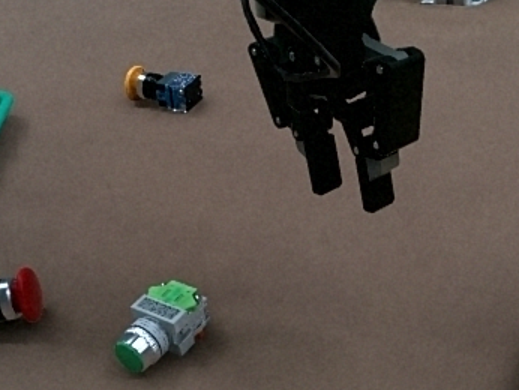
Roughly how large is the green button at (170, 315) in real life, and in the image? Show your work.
Physical size ≈ 6.7 cm
Edges: (123, 364), (197, 289)
Apparent size = √((197 - 123)² + (364 - 289)²) = 105 px
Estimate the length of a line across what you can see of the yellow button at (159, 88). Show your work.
Physical size ≈ 8.4 cm
Edges: (124, 84), (202, 93)
Apparent size = √((202 - 124)² + (93 - 84)²) = 79 px
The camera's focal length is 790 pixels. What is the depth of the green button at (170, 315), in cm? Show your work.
Distance from the camera = focal length · physical size / apparent size = 790 · 6.7 / 105 = 50.4 cm
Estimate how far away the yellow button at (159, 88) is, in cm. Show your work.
Distance from the camera = focal length · physical size / apparent size = 790 · 8.4 / 79 = 84.0 cm
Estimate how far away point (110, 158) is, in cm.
77.0
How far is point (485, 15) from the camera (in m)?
1.039
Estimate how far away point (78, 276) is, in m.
0.608
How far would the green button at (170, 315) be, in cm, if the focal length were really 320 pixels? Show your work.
Distance from the camera = focal length · physical size / apparent size = 320 · 6.7 / 105 = 20.4 cm
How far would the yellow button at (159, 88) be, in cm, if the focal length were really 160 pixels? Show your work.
Distance from the camera = focal length · physical size / apparent size = 160 · 8.4 / 79 = 17.0 cm
